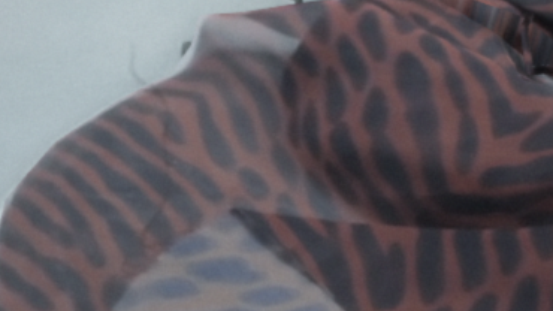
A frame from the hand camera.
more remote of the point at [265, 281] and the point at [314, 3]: point at [314, 3]
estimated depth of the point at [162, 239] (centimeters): 30
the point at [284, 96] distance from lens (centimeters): 34
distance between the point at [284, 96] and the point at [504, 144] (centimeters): 7
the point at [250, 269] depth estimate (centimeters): 30
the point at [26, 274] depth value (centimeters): 29
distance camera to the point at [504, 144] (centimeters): 30
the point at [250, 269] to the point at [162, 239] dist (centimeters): 3
